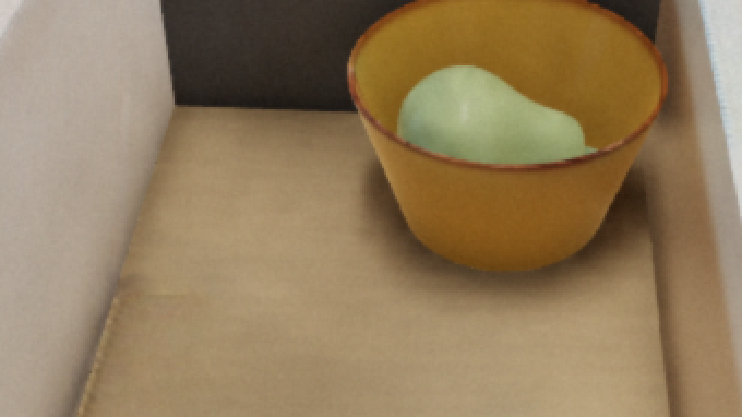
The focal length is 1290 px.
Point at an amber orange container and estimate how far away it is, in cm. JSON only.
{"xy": [459, 27], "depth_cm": 37.1}
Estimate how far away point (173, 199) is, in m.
0.369
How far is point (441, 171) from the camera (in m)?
0.315
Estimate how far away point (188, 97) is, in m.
0.399
